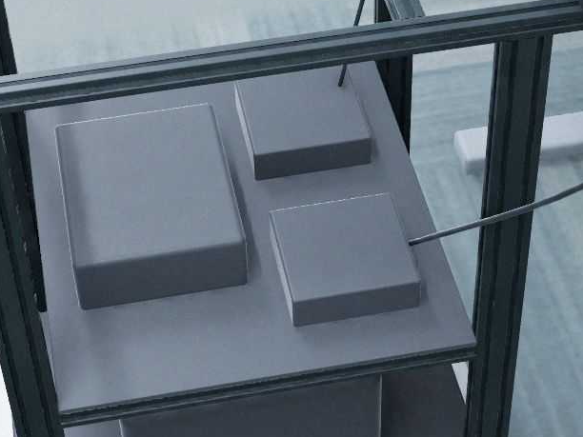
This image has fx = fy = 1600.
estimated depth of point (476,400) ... 4.9 ft.
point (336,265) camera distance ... 4.8 ft.
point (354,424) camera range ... 5.2 ft.
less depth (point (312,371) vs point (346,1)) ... Point (312,371).
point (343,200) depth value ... 5.0 ft.
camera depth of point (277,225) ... 4.9 ft.
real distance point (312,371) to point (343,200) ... 0.6 ft.
